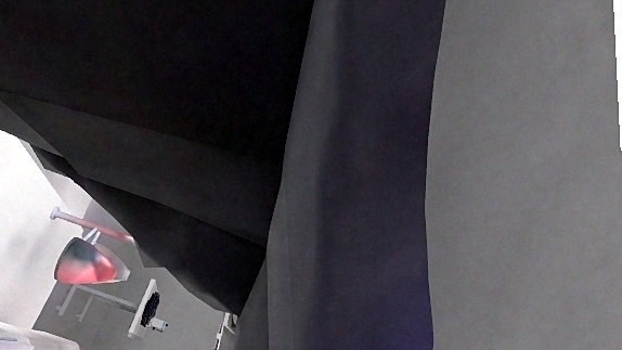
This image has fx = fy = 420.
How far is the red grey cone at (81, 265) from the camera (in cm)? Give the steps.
Actual size ≈ 9.9 cm
Endpoints: (63, 255), (108, 280)
Size in pixels = √((108 − 63)² + (280 − 255)²) = 51 px
Depth = focal length × actual size ÷ size in pixels = 420 × 9.9 ÷ 51 = 81.5 cm
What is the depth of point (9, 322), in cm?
97.1
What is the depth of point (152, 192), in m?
0.228
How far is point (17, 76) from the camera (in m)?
0.155
